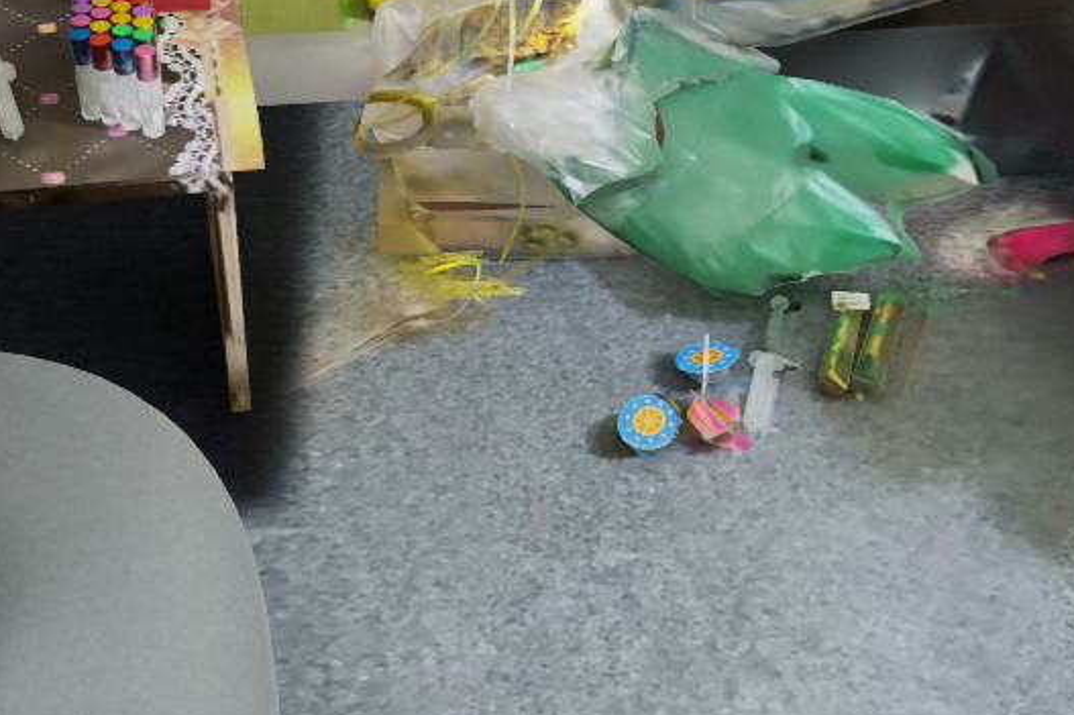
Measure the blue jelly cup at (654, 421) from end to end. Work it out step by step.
Actual span ~ 5.3 cm
Edge pixels: (618, 421), (680, 421)
Span in the image = 680 - 618 = 62 px
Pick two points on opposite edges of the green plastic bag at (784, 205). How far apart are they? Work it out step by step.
Actual span ~ 19.4 cm
Edge pixels: (767, 290), (810, 79)
Span in the image = sqrt((810 - 767)**2 + (290 - 79)**2) = 215 px
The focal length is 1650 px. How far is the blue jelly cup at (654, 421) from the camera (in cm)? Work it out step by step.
Depth = focal length * actual span / span in the image = 1650 * 5.3 / 62 = 141.0 cm
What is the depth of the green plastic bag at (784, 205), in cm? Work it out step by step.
Depth = focal length * actual span / span in the image = 1650 * 19.4 / 215 = 148.9 cm
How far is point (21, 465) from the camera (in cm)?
100.9
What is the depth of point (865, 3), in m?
1.47
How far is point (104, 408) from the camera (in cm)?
106.0
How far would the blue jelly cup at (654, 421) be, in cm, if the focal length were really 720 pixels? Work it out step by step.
Depth = focal length * actual span / span in the image = 720 * 5.3 / 62 = 61.5 cm
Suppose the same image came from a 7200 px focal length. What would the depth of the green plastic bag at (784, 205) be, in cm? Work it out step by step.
Depth = focal length * actual span / span in the image = 7200 * 19.4 / 215 = 649.7 cm
